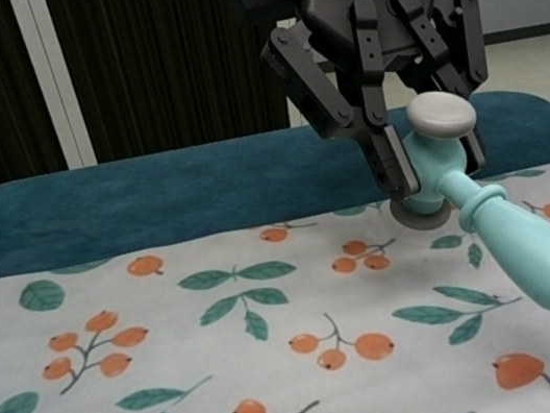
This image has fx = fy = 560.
Prompt: Estimate the true distance between the spot at pixel (9, 379) and the light blue toy hammer seen at (547, 266). Give it in centimeters. A rough figure will do.
Response: Close to 30 cm.

Prompt: Looking at this photo, what's the depth of the light blue toy hammer seen at (547, 266), in centimeters? A rough figure will do.
Response: I'd estimate 23 cm.

Prompt: How far apart are the spot at pixel (27, 361) and the spot at pixel (268, 305) in real space, point to point, in centimeters? A rough figure will do.
Response: ~15 cm

Prompt: For this image, determine the depth of the spot at pixel (27, 361). Give it in centimeters. A rough figure will do.
Response: Somewhere near 35 cm.

